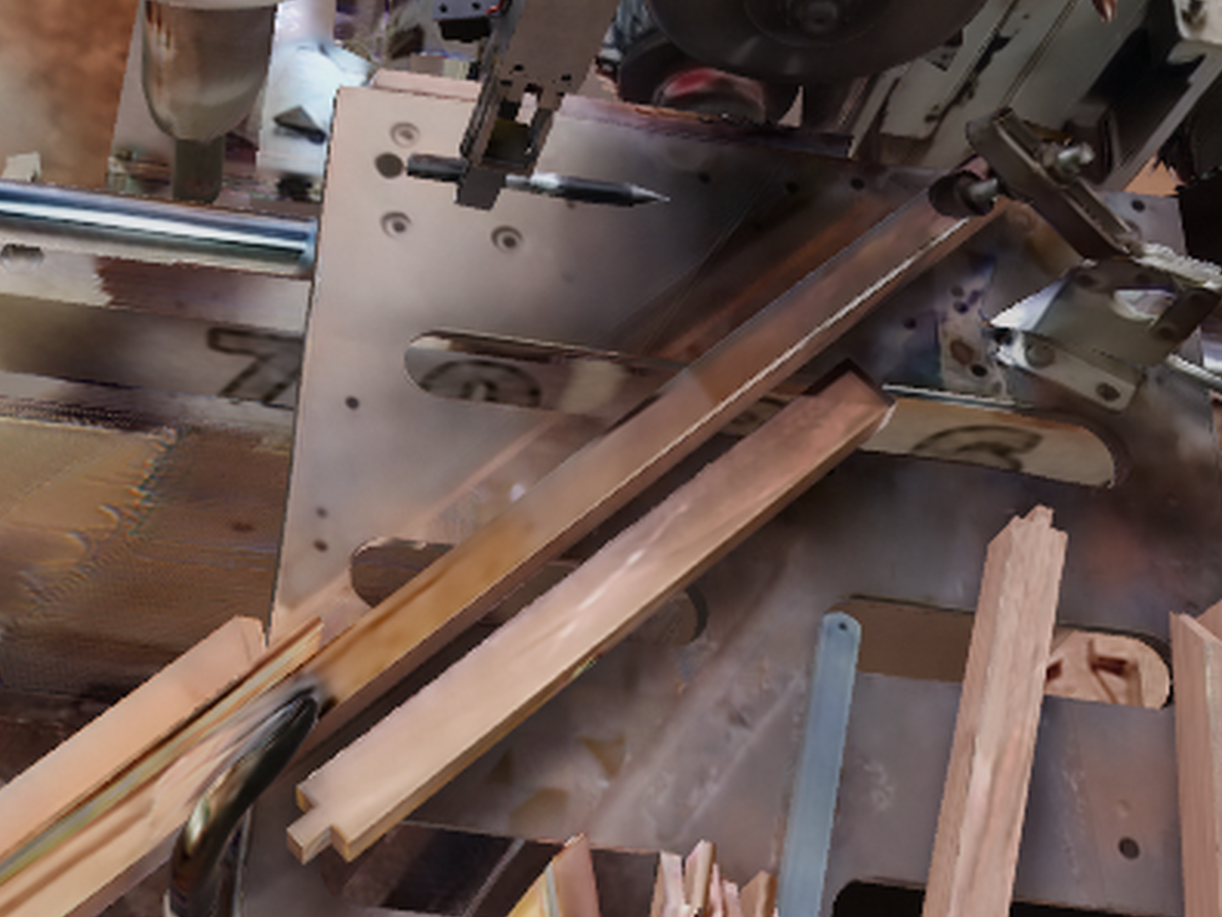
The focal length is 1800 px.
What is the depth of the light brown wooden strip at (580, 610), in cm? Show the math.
True size ≈ 4.4 cm
Opposite edges: (558, 582), (612, 648)
Size in pixels = √((612 - 558)² + (648 - 582)²) = 85 px
Depth = focal length × true size / size in pixels = 1800 × 4.4 / 85 = 93.2 cm
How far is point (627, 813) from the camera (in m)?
0.878
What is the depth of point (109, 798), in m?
0.830
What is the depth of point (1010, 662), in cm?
89.6
